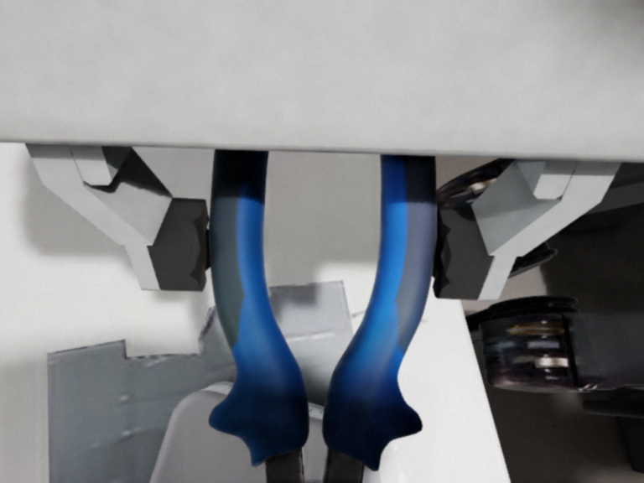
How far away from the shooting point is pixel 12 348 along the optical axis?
0.270 metres

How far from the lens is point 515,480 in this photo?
0.930 meters

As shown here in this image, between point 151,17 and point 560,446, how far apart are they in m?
1.111

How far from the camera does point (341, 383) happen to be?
10.5 centimetres

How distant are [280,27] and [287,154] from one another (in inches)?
9.73

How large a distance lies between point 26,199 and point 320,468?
0.242m

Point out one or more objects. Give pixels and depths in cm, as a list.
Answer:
- blue pliers (366, 429): 10.0 cm

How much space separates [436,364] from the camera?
0.270 m

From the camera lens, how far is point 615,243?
42.53 inches

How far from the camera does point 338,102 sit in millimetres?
71

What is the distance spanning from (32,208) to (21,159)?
0.118 feet

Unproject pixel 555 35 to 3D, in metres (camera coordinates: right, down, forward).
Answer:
(0.032, -0.028, 0.064)

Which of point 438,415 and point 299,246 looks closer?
point 438,415

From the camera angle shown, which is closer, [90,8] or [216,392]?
[90,8]

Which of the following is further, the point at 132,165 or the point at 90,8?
the point at 132,165

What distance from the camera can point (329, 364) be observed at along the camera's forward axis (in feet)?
0.883

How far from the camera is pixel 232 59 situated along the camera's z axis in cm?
6.7

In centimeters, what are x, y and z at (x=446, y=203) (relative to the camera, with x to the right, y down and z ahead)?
(15.2, -4.6, 57.6)
